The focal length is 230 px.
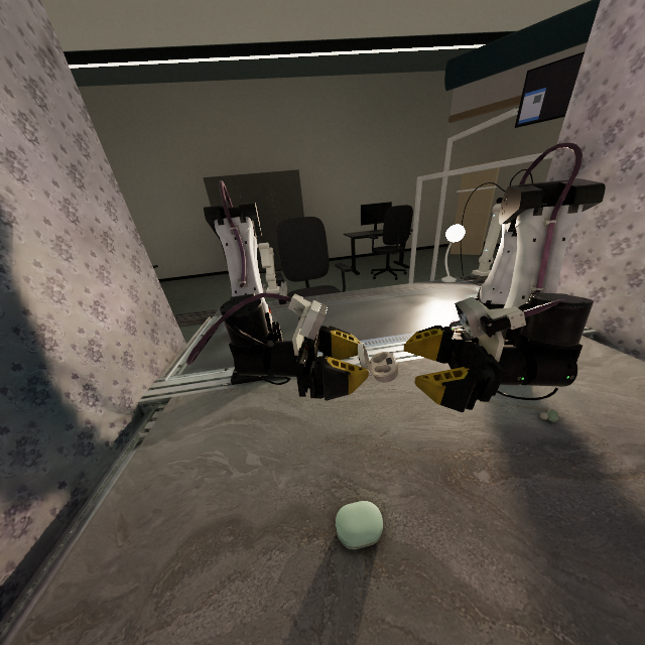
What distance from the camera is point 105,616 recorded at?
247mm

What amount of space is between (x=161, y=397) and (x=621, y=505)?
0.827 metres

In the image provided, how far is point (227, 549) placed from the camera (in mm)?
288

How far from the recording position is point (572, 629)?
0.213 metres

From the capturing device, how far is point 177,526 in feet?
1.032

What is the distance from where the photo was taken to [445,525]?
11.39 inches

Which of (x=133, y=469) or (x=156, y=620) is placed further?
(x=133, y=469)

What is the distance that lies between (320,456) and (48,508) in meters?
0.426

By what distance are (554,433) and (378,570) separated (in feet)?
1.201

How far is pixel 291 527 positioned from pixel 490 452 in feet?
1.071

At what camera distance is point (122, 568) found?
0.920 feet

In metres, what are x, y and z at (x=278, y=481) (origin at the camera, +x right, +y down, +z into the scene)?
(-0.069, 0.250, 0.356)

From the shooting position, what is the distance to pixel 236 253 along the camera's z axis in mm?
404

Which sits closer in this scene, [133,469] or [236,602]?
[236,602]

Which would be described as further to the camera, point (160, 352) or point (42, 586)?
point (160, 352)

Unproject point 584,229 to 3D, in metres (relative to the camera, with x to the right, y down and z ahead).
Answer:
(0.740, -0.264, 0.639)

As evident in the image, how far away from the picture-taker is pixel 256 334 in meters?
0.322
